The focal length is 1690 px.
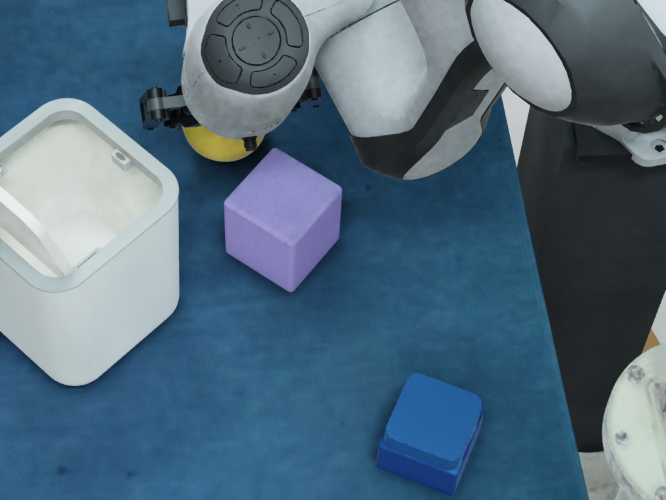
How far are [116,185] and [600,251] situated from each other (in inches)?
20.65

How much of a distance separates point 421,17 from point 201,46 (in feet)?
0.598

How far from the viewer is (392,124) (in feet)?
3.734

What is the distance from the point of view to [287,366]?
1.370 meters

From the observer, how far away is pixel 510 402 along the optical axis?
4.457 ft

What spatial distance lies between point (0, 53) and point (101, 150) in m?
0.255

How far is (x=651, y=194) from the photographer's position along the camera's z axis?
1.567 m

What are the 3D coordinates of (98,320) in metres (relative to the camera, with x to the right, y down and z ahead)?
(-0.177, 0.053, 1.277)

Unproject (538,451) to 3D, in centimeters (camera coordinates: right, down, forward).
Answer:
(16.2, 15.9, 133.6)

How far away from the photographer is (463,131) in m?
1.133

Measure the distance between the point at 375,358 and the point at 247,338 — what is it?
10.6 cm

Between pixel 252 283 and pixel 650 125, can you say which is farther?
pixel 252 283

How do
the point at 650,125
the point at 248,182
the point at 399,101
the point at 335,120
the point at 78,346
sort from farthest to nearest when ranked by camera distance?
the point at 335,120, the point at 248,182, the point at 78,346, the point at 399,101, the point at 650,125

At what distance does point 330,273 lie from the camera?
4.656 feet

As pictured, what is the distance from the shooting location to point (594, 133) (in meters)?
1.498

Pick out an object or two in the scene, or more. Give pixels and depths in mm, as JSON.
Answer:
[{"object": "white bin", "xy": [92, 252], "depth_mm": 1238}, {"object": "blue block", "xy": [428, 448], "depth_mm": 1274}, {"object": "purple cube block", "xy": [268, 212], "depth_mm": 1358}]

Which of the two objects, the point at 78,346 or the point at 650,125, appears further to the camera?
the point at 78,346

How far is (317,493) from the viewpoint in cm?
131.0
